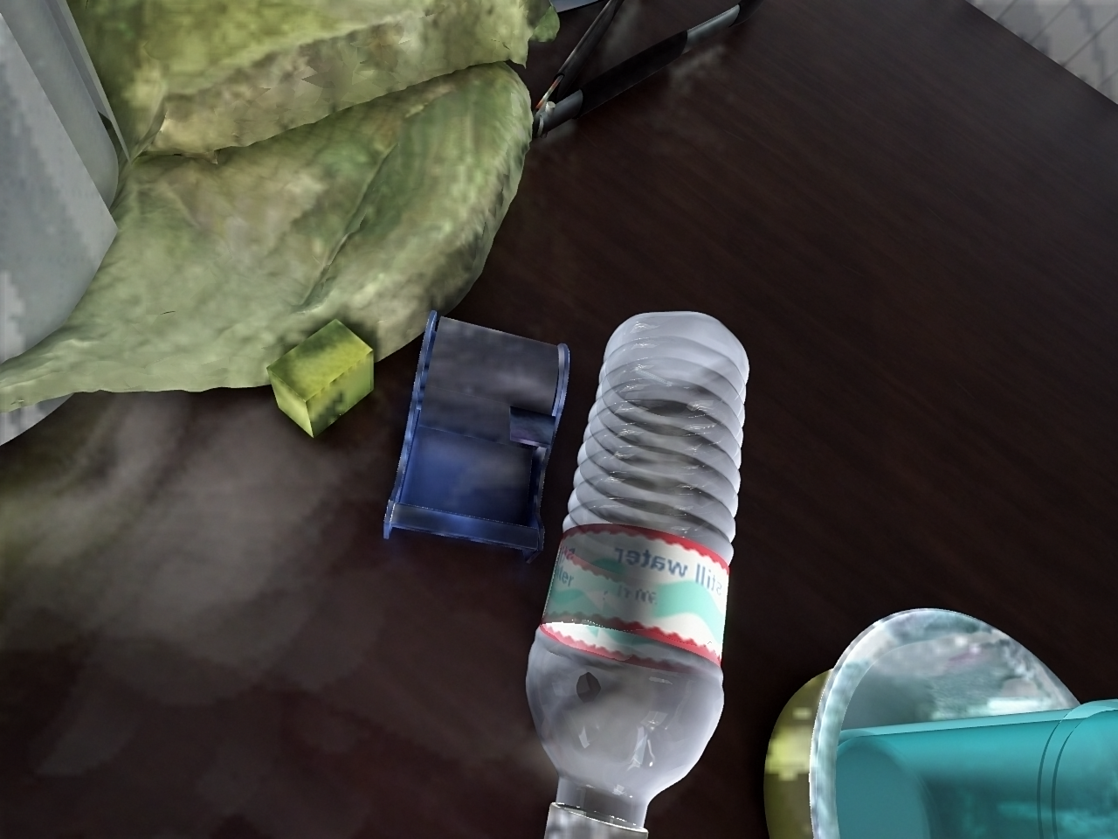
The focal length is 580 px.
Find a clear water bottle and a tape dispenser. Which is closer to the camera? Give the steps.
Clear water bottle: at (675, 480), depth ~ 19.8 cm
Tape dispenser: at (445, 469), depth ~ 24.0 cm
Depths: 19.8 < 24.0
Closer: clear water bottle
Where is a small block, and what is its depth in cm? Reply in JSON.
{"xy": [347, 368], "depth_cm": 21.4}
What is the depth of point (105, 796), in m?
0.171
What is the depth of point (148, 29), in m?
0.234
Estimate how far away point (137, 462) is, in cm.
21.2
